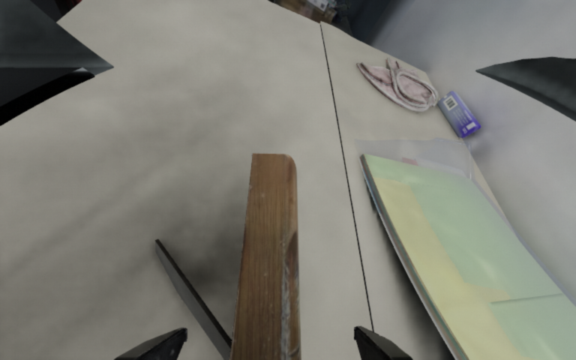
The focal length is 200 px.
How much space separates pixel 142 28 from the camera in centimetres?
29.1

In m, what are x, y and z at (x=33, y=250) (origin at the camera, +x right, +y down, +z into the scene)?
(-0.190, 0.053, 0.147)

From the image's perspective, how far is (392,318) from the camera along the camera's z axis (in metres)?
0.224

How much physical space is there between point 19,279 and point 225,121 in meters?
0.223

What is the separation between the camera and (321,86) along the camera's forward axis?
15.47 inches

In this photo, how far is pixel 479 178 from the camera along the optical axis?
1.496ft

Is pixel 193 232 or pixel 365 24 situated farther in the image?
pixel 365 24

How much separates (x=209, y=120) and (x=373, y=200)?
259 millimetres

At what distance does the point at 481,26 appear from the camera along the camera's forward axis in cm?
53.9

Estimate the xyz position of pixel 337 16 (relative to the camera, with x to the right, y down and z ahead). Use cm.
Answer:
(26.3, -87.3, 105.5)

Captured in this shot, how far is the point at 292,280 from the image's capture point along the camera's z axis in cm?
8.9

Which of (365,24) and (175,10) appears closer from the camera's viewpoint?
(175,10)

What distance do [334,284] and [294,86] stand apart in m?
0.322

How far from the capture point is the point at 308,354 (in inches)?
7.07

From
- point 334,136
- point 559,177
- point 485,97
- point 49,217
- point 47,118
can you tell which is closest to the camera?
point 49,217

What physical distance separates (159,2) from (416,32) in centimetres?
85.3

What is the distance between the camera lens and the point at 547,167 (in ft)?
1.264

